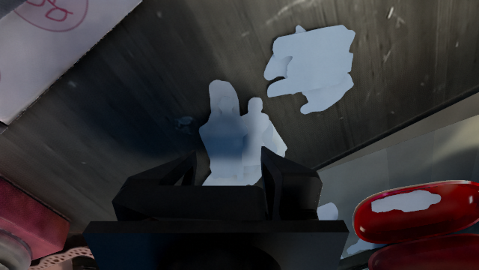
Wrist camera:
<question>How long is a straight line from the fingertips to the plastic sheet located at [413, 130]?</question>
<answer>approx. 0.195 m</answer>
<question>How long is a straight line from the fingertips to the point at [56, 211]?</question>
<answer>approx. 0.214 m</answer>
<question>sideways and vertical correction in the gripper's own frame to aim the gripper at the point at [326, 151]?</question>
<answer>right: 0.102 m and down: 0.029 m</answer>
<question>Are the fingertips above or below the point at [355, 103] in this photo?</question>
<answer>below</answer>
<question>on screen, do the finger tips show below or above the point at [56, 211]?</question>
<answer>above</answer>
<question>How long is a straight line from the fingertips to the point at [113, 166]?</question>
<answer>approx. 0.123 m</answer>
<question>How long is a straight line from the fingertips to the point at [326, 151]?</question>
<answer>approx. 0.117 m</answer>
